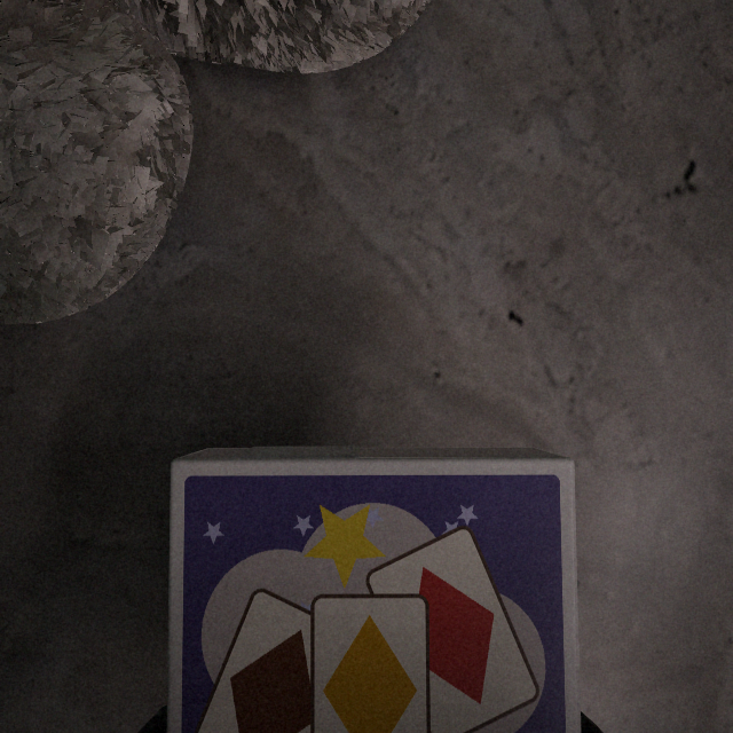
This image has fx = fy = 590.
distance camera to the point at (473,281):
0.165 m
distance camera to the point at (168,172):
0.107 m
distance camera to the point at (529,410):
0.163 m
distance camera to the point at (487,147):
0.167 m
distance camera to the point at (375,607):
0.078 m
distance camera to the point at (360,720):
0.077 m
